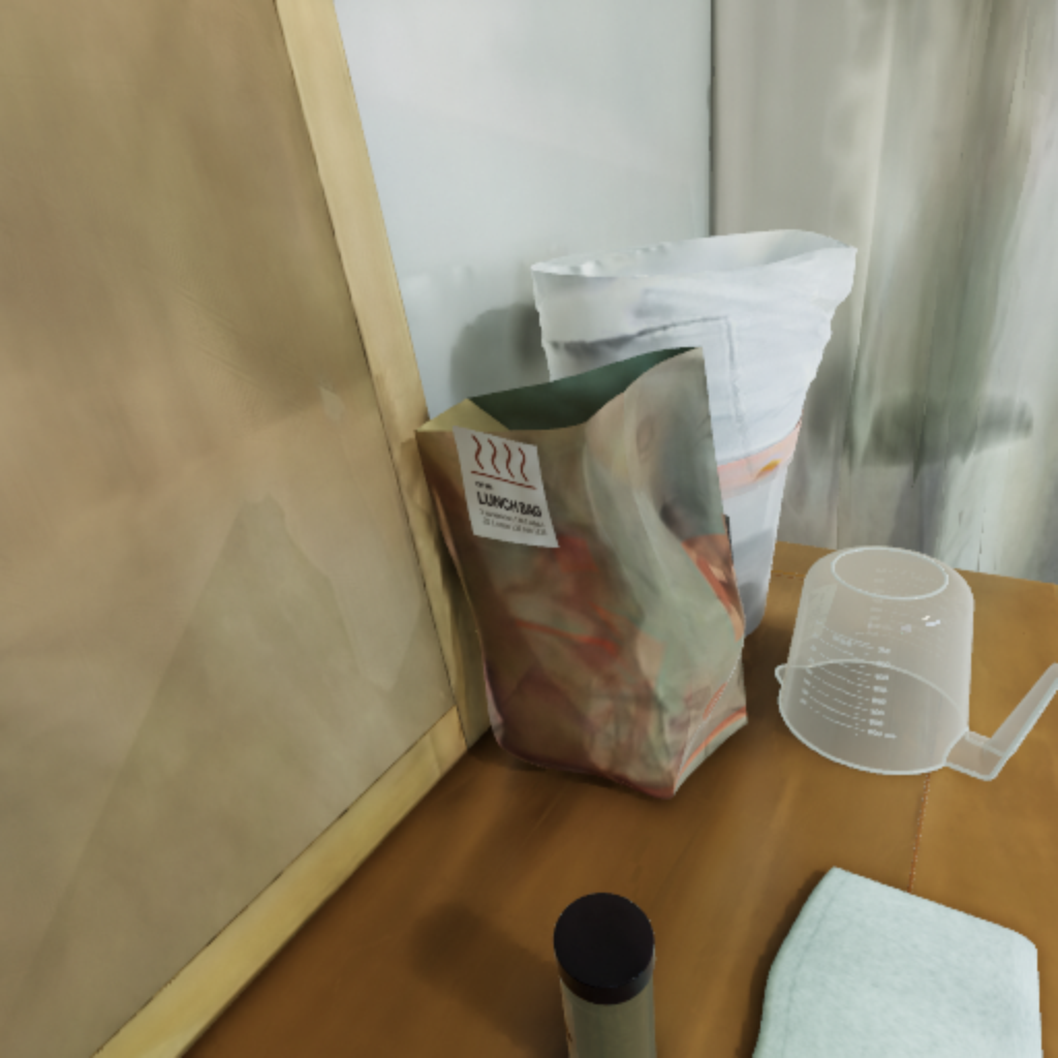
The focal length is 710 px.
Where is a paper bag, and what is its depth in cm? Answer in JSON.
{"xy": [536, 492], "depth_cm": 41.2}
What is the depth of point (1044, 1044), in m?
0.335
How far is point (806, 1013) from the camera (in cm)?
34.8
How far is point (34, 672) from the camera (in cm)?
29.8
